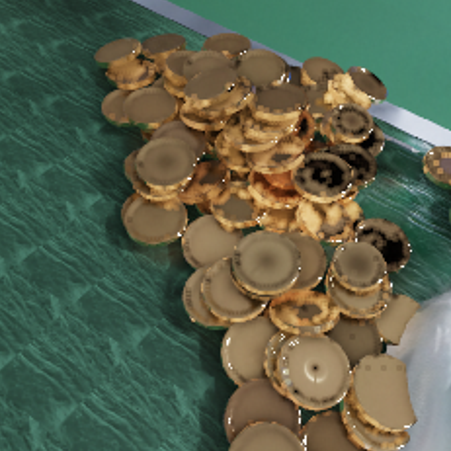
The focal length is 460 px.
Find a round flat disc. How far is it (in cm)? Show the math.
Location: (364, 264)
Endpoints: (332, 265), (386, 265)
Span in the image = 386 - 332 = 54 px
Physical span ≈ 6.1 cm
Distance = focal length * physical span / span in the image = 460 * 6.1 / 54 = 52.0 cm
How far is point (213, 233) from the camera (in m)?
0.55
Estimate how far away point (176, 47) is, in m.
0.72
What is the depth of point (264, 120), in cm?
58.1
